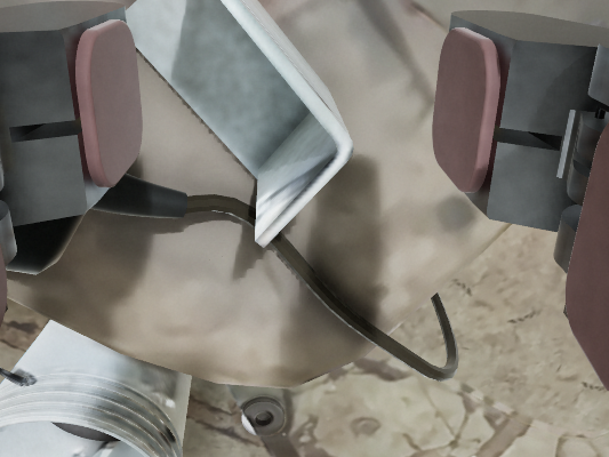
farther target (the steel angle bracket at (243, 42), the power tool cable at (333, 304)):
the power tool cable
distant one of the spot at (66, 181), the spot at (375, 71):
the spot at (375, 71)
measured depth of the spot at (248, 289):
27.0 centimetres
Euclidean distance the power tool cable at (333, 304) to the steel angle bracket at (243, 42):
11.3 centimetres
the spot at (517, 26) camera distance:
11.9 centimetres
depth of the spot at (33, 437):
105.4 centimetres
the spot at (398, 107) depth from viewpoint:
24.2 centimetres
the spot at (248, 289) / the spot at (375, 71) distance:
10.6 centimetres
